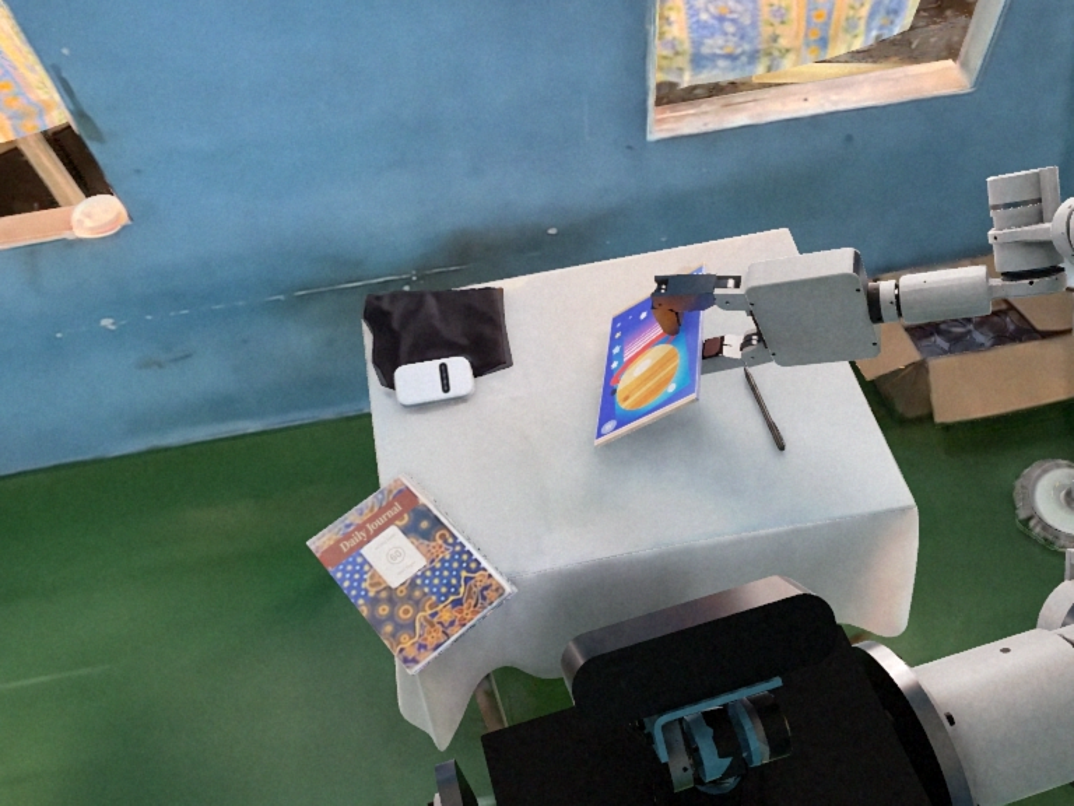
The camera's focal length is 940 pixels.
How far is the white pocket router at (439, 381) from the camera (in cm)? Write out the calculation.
Real size ≈ 10.7 cm
Endpoints: (396, 389), (472, 376)
Size in the image = √((472 − 396)² + (389 − 376)²) = 77 px
Depth = focal length × real size ÷ size in the image = 940 × 10.7 ÷ 77 = 130.6 cm
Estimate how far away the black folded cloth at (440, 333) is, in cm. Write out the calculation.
Real size ≈ 19.5 cm
Endpoints: (372, 343), (506, 324)
Size in the image = √((506 − 372)² + (343 − 324)²) = 135 px
Depth = focal length × real size ÷ size in the image = 940 × 19.5 ÷ 135 = 135.8 cm
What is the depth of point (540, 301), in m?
1.384
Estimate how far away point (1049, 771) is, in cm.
70.0
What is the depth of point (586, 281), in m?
1.400
